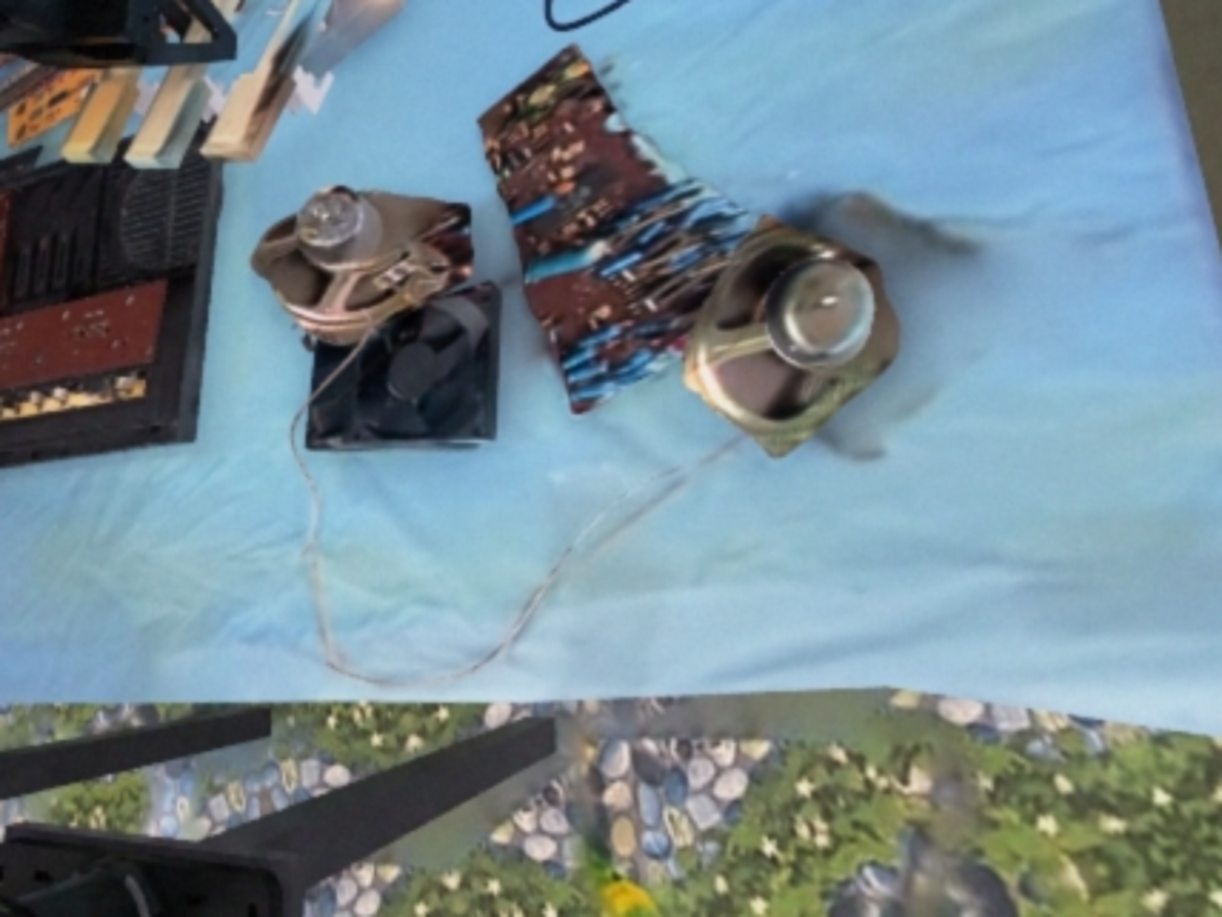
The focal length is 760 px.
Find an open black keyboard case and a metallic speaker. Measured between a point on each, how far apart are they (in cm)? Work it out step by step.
Open black keyboard case: at (87, 324), depth ≈ 50.2 cm
Metallic speaker: at (404, 232), depth ≈ 42.4 cm
Offset across the image ≈ 22.2 cm
Depth offset = 50.2 − 42.4 = 7.8 cm
Distance = √(offset across the image² + depth offset²) = √(22.2² + 7.8²) = 23.5 cm
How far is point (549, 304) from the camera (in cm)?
39.8
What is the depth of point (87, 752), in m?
0.881
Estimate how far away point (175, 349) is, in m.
0.490
